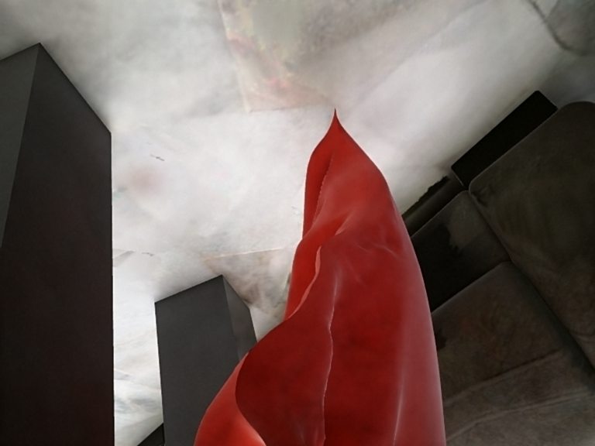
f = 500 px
Which is farther out, the surface at x=321, y=72 or the surface at x=413, y=255? surface at x=321, y=72
Camera-to-surface at x=527, y=355 range, in meters? A rough figure will do. 0.65
Do you think the surface at x=45, y=382 or the surface at x=257, y=25 is closer to the camera? surface at x=45, y=382
Report the depth value at the surface at x=389, y=198. Use meters. A rough figure will do. 0.41
In three-dimensional space, how far apart are the surface at x=45, y=382 and the surface at x=321, y=72, in meters? A rough figure will do. 0.51
